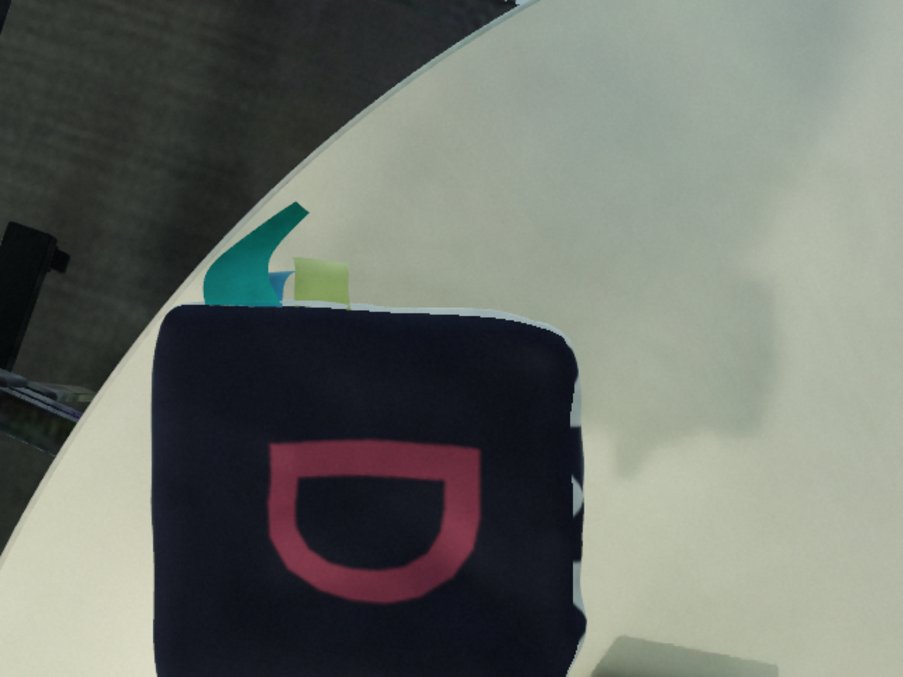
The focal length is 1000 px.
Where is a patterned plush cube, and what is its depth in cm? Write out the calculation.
Pixel: (275, 450)
Endpoints: (152, 463), (584, 463)
Size in pixels = 584 − 152 = 432 px
Actual size ≈ 8.1 cm
Distance from the camera = focal length × actual size ÷ size in pixels = 1000 × 8.1 ÷ 432 = 18.8 cm
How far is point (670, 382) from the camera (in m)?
0.349
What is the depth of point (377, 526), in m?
0.185
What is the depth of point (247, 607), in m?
0.185
